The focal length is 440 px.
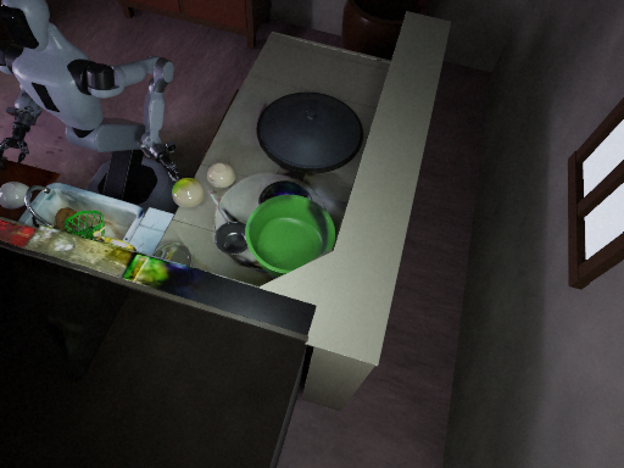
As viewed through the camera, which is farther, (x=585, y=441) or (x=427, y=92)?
(x=427, y=92)

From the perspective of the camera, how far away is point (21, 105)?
2.025m

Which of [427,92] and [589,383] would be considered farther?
[427,92]

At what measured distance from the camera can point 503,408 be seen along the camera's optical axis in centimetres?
173.9

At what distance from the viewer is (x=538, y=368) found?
156.2 cm

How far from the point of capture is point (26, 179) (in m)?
2.174

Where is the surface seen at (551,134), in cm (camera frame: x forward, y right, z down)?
(205.1, 110.5, -45.8)

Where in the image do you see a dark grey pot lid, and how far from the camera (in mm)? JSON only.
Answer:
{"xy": [294, 135], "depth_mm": 2259}

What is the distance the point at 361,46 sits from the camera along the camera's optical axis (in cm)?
315.6

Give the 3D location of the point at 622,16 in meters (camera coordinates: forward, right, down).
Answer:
(1.684, 1.175, -0.824)

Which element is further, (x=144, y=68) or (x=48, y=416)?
(x=144, y=68)

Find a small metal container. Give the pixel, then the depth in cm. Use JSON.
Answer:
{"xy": [234, 241], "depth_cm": 200.3}

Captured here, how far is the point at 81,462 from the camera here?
1286mm

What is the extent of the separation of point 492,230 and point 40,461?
7.495 ft

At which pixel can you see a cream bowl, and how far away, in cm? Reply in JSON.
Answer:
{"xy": [227, 177], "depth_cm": 215.3}

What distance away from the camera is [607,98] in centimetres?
161.7

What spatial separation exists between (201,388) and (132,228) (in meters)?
0.945

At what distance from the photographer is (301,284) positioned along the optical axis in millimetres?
1591

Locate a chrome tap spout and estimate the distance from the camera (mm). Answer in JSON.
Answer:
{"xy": [34, 213], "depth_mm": 1759}

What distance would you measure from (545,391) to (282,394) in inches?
34.22

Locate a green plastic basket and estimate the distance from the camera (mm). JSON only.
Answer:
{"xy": [88, 235], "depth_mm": 1894}

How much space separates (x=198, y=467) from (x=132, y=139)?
5.698ft
